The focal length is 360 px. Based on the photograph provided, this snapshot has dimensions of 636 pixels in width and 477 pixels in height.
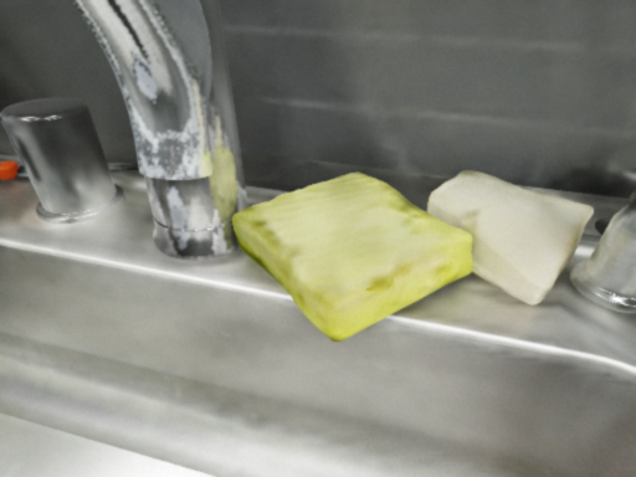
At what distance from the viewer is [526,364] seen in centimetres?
15.5

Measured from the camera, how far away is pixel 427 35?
234 millimetres

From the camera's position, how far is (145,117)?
0.483 ft

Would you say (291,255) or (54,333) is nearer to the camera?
(291,255)

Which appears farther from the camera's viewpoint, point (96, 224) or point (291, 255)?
point (96, 224)

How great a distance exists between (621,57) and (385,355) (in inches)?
9.01

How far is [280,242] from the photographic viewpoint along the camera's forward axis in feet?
0.561

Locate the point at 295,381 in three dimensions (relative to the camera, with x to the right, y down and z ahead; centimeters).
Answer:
(-1.3, 8.3, 20.7)

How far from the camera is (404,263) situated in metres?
0.154

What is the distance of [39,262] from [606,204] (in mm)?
363

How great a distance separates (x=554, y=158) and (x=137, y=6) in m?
0.269

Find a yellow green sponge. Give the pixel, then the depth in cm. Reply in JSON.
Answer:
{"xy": [336, 263], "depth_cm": 15.5}

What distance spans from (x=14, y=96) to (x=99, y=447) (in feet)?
1.057

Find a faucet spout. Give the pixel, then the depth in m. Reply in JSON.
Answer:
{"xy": [163, 75], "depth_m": 0.135}

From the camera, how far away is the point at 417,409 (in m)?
0.193

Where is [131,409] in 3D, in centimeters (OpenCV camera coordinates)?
(-12.8, 11.7, 24.7)

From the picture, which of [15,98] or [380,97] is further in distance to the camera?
[15,98]

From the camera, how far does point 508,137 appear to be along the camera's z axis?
0.257 meters

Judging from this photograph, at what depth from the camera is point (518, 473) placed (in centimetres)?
20.2

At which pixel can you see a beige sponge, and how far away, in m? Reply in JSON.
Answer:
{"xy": [543, 224], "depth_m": 0.179}
